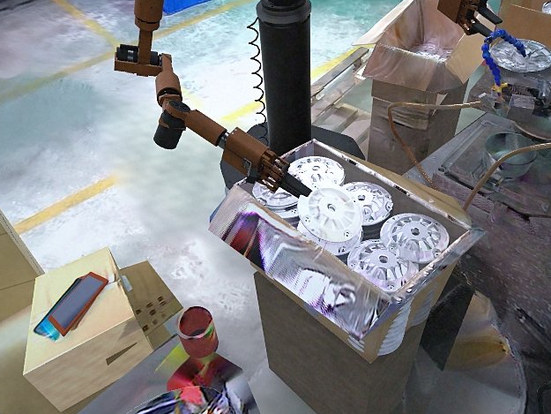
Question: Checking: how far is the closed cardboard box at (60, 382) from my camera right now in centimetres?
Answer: Roughly 117.5 cm.

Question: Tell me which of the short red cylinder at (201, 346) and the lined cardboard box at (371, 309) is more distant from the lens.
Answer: That would be the short red cylinder.

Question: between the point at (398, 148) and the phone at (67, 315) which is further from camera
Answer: The point at (398, 148) is further.

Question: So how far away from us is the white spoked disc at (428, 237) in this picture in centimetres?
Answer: 100.4 cm from the camera.

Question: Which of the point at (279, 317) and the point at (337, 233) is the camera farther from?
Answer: The point at (279, 317), by depth.

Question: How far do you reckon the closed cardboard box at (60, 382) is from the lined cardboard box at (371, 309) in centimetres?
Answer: Close to 78.4 cm.

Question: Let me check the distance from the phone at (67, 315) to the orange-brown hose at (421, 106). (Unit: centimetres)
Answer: I get 97.4 cm.

